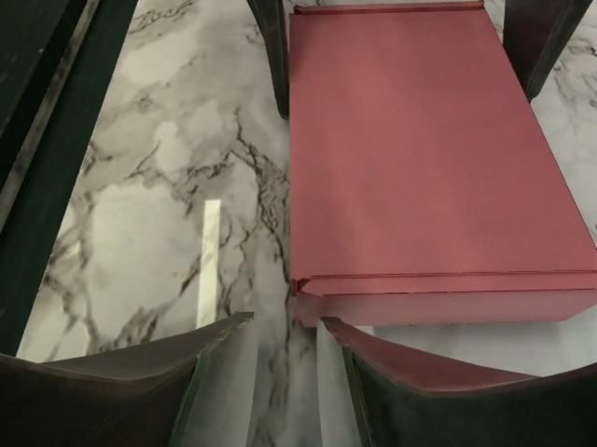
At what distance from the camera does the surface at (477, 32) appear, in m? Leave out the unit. 0.144
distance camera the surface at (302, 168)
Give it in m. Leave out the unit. 0.113
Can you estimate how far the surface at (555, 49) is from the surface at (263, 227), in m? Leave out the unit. 0.116
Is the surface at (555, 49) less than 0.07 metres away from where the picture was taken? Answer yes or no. no
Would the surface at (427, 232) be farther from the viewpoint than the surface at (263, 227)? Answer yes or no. no
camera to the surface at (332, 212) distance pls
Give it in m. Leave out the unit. 0.105
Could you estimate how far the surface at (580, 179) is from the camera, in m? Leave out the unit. 0.139
